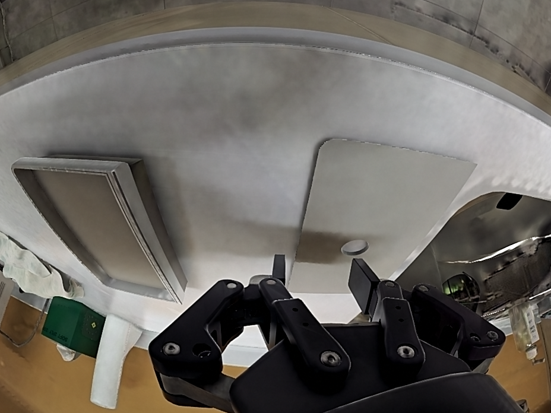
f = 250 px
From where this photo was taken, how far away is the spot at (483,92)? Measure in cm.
7.8 centimeters.
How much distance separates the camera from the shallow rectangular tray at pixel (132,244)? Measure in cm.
16.5 centimeters.
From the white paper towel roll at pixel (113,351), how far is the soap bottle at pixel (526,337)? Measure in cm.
102.3 centimeters.
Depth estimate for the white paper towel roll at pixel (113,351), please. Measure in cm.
39.9 centimeters.
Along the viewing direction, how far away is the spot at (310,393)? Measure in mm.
54 millimeters.
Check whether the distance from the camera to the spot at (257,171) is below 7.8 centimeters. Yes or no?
No.
